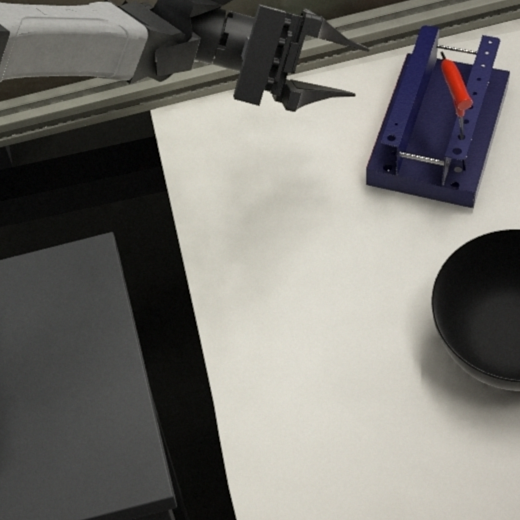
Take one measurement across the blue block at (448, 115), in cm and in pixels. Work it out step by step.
Physical size ≈ 12.5 cm
Opposite edges: (390, 99), (495, 129)
Size in the image = √((495 − 390)² + (129 − 99)²) = 109 px
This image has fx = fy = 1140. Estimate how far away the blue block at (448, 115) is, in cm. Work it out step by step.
Depth = focal length × physical size ÷ size in the image = 1140 × 12.5 ÷ 109 = 130.7 cm
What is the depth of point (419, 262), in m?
1.232
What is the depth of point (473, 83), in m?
1.269
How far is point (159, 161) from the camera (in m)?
1.682
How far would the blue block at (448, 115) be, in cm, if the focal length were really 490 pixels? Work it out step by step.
Depth = focal length × physical size ÷ size in the image = 490 × 12.5 ÷ 109 = 56.2 cm
